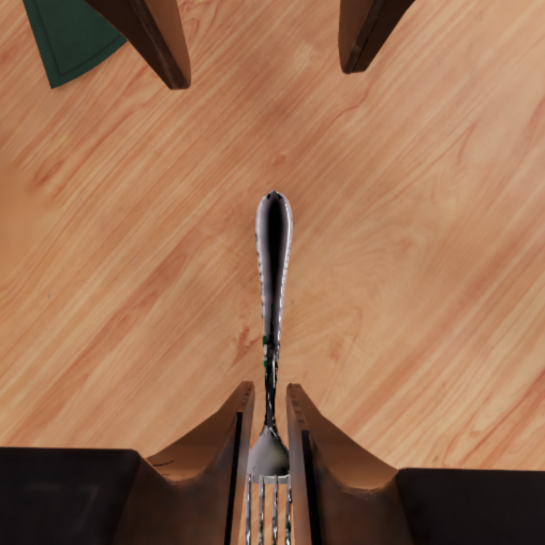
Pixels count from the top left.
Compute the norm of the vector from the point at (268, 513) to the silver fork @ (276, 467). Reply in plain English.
Approximately 3.2 inches.
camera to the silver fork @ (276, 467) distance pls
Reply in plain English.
The silver fork @ (276, 467) sits about 5.5 inches away.
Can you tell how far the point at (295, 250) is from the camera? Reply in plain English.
Roughly 7.7 inches.
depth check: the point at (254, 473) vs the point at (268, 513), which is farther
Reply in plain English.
It would be the point at (268, 513).
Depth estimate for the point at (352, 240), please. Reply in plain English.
It's about 7.6 inches away.
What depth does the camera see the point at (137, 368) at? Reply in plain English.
About 7.9 inches.
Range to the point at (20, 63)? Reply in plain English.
8.0 inches, roughly.
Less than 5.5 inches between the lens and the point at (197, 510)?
Yep.
